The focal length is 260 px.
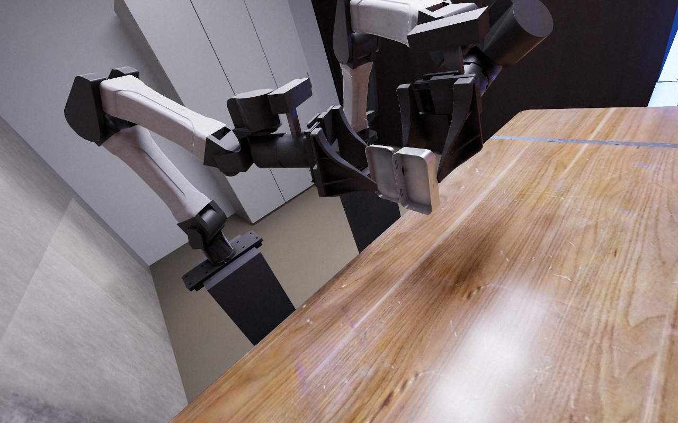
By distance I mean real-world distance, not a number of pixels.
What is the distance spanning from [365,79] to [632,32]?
168.5cm

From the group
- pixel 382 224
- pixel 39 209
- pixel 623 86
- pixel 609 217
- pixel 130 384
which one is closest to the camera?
pixel 609 217

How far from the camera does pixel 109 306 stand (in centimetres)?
127.2

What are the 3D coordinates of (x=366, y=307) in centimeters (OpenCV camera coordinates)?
(4.5, 15.5, 42.5)

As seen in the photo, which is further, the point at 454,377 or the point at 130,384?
the point at 130,384

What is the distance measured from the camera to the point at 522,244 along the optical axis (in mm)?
438

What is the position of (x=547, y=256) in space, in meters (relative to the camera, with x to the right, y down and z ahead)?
(0.321, 0.069, 0.406)

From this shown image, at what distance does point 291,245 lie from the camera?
2140 millimetres

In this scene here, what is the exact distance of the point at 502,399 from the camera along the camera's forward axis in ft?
0.924

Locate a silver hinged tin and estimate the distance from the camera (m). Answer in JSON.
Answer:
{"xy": [421, 193], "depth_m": 0.390}

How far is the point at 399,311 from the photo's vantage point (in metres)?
0.403

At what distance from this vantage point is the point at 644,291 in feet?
1.074

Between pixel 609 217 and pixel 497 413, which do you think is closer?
pixel 497 413

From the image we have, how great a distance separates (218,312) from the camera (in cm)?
175.5

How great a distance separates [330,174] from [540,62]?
80.38 inches

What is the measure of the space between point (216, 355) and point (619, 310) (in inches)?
67.07

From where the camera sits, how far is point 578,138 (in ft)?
2.102

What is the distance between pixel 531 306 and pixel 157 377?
1.531m
